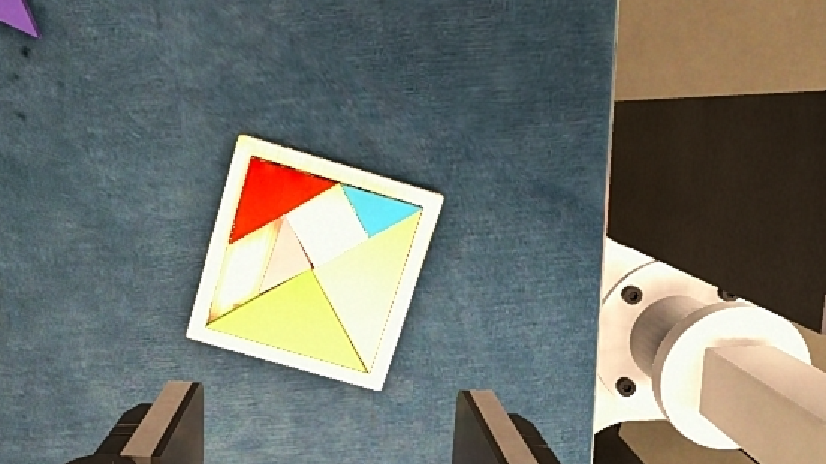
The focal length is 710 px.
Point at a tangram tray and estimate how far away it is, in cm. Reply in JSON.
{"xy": [228, 285], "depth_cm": 40.4}
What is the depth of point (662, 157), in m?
0.62
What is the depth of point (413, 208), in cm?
38.9
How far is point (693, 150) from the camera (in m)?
0.56
